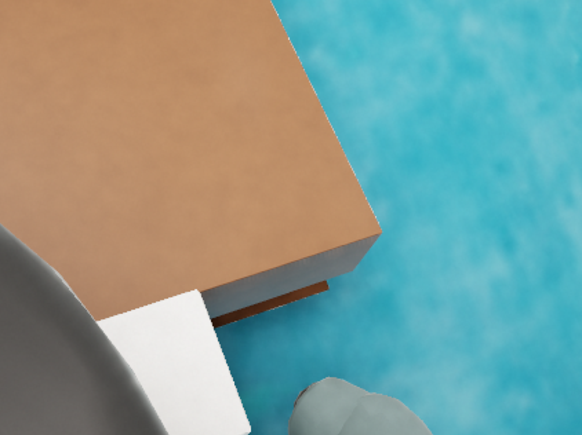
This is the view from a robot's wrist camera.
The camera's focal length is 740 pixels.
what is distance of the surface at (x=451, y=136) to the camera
19.5 cm.
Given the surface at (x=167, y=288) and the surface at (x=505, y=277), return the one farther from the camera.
The surface at (x=505, y=277).
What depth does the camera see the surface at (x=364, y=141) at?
18.8 cm.
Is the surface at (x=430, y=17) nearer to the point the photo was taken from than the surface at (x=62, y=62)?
No.
